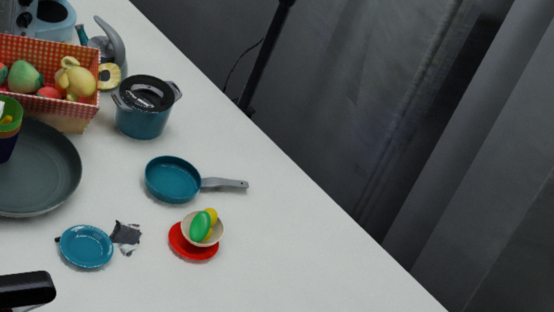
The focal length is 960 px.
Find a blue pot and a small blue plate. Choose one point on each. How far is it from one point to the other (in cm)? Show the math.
Blue pot: pixel (135, 128), depth ≈ 191.9 cm
Small blue plate: pixel (88, 242), depth ≈ 173.9 cm
Difference in the image plane ≈ 24.1 cm
Depth difference = 191.9 − 173.9 = 18.0 cm
Total distance = √(difference in the image plane² + depth difference²) = √(24.1² + 18.0²) = 30.1 cm
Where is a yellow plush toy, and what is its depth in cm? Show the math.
Position in the image: (70, 75)
Edge pixels: (61, 87), (87, 69)
Size in pixels = √((87 − 61)² + (87 − 69)²) = 32 px
Real size ≈ 6.1 cm
Distance from the camera = focal length × real size / size in pixels = 960 × 6.1 / 32 = 183.0 cm
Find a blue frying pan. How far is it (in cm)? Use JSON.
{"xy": [165, 185], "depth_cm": 187.9}
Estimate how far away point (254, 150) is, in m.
2.006
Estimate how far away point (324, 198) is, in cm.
196.1
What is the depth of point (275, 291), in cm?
176.8
